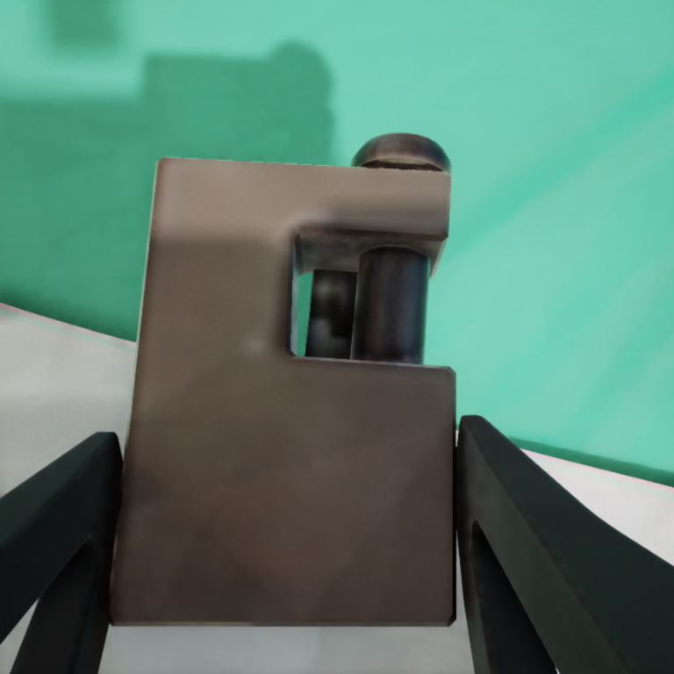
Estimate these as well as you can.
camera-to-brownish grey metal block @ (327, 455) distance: 10.1 cm
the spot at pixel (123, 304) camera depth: 18.6 cm
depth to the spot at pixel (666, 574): 6.0 cm
